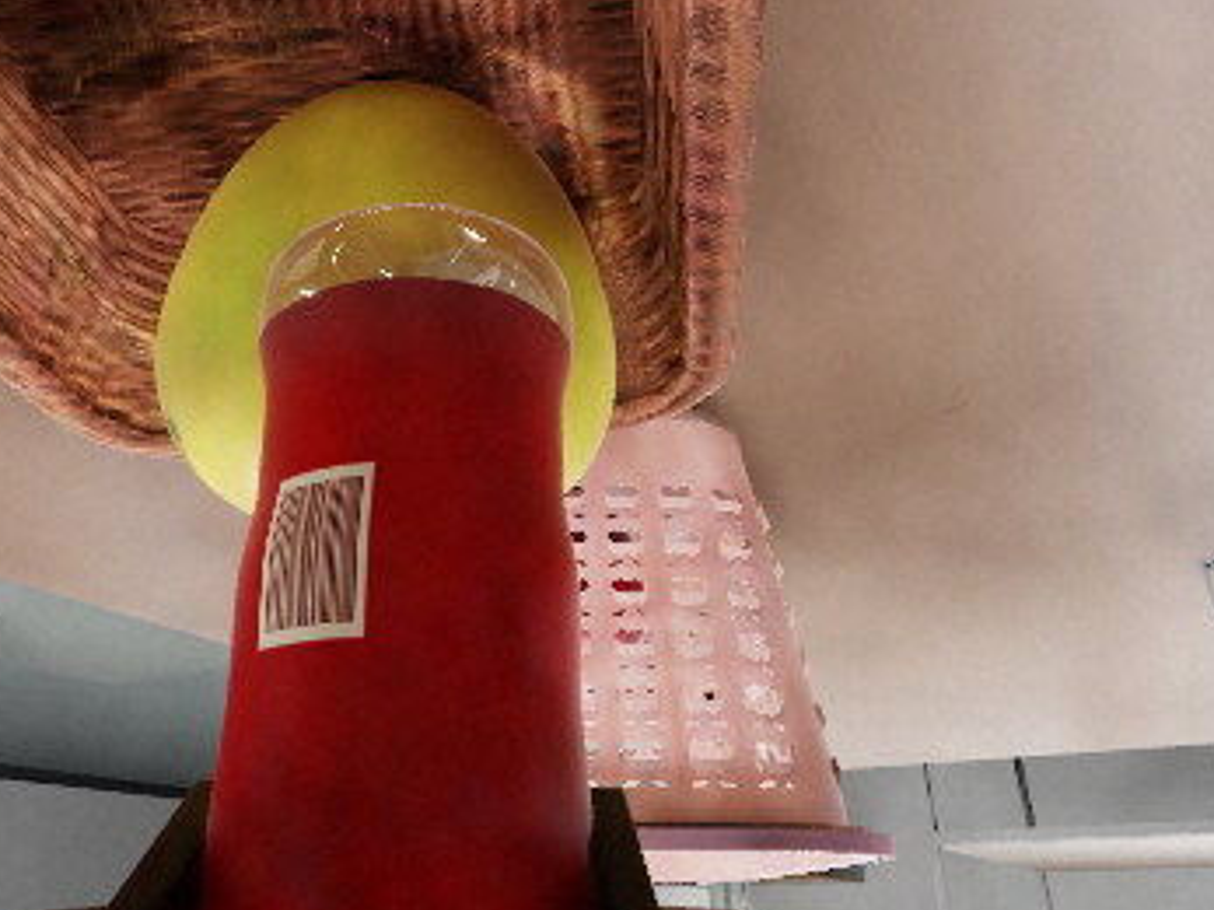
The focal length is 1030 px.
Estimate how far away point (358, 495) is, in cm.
13.6
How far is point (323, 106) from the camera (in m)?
0.23
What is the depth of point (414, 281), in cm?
14.8
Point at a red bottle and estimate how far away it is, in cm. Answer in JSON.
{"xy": [442, 369], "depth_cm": 14.5}
